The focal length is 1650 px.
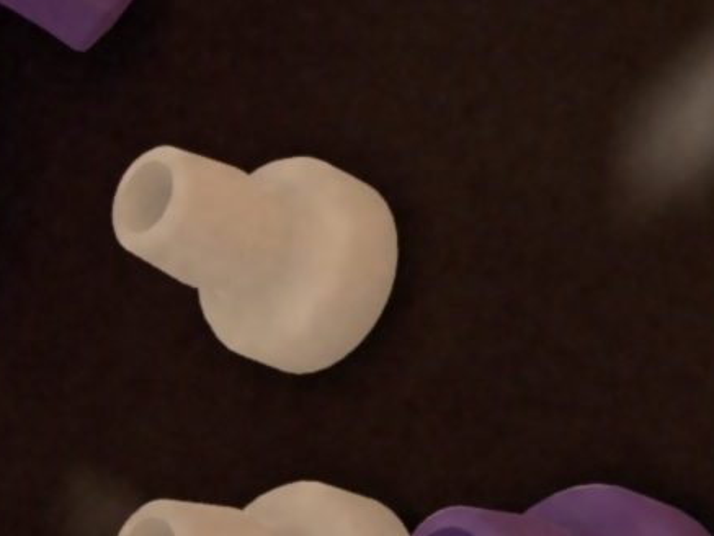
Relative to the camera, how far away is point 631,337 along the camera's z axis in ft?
0.548

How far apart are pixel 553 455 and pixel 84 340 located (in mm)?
84

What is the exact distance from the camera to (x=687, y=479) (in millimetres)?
157

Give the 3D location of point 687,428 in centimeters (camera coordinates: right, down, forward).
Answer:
(3.2, 1.6, 15.9)

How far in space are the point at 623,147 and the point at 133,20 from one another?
95 millimetres

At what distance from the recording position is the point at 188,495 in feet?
0.671

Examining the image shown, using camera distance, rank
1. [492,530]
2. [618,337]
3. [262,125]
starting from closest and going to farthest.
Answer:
[492,530], [618,337], [262,125]

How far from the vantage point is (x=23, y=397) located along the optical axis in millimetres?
234

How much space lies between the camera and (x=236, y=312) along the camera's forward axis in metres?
0.191

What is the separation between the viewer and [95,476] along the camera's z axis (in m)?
0.218

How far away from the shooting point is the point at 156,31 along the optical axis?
0.240 metres

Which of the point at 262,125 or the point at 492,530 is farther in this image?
the point at 262,125

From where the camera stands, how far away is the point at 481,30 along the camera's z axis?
196 mm

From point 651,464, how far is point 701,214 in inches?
1.03

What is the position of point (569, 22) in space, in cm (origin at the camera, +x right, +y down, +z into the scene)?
(2.4, -2.8, 18.7)

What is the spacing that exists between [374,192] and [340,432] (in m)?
0.029

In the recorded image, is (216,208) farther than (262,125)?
No

